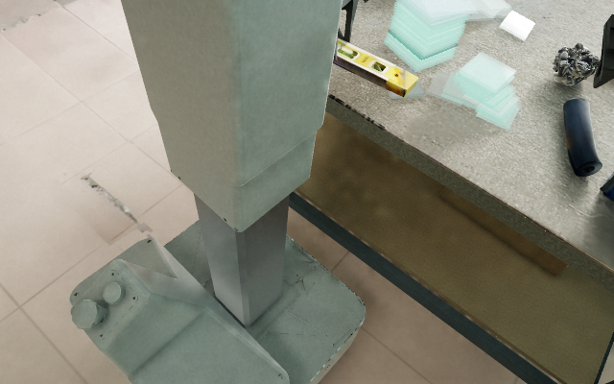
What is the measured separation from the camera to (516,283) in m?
1.172

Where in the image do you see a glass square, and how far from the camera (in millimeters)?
(493, 80), 700 millimeters

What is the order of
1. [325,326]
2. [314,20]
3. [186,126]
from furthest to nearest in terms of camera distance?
[325,326], [186,126], [314,20]

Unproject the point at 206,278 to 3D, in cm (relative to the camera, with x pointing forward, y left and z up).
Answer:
(109.2, 24.9, -21.6)

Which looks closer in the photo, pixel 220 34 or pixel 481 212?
pixel 220 34

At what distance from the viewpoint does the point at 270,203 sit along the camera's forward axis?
2.118 ft

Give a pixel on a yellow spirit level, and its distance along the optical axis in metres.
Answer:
[358, 58], 0.702 metres

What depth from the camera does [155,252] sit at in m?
0.950

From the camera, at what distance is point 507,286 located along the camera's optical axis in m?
1.164

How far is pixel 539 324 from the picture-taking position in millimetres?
1109

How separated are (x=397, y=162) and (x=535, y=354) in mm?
643

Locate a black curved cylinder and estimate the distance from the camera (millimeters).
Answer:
(577, 124), 695 millimeters

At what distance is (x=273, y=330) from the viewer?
103.0cm

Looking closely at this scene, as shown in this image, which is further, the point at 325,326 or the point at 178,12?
the point at 325,326

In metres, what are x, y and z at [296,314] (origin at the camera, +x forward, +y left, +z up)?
(1.059, 0.024, -0.295)

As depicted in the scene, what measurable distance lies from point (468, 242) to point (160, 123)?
945 millimetres

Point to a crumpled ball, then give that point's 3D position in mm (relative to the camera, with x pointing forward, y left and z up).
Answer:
(572, 60), at (775, -468, 233)

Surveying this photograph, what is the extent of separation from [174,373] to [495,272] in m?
0.858

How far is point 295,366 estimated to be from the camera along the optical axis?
98.8cm

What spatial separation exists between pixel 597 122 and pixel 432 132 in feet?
0.990

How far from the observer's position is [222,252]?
809 millimetres
